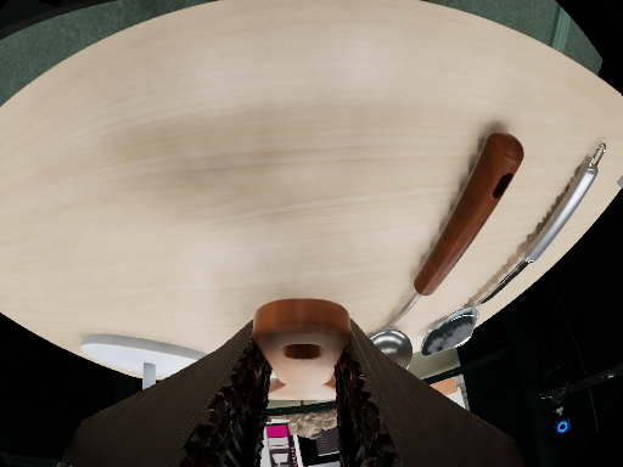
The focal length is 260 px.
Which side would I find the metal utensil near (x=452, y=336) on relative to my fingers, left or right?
right

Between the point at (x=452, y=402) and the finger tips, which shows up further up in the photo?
the finger tips

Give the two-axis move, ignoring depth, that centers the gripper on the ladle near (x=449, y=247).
right by 3.1 inches, up by 0.4 inches

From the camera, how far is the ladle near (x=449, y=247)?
5.2 inches

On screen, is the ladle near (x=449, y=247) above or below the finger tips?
above

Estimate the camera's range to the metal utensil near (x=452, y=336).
13.6 inches

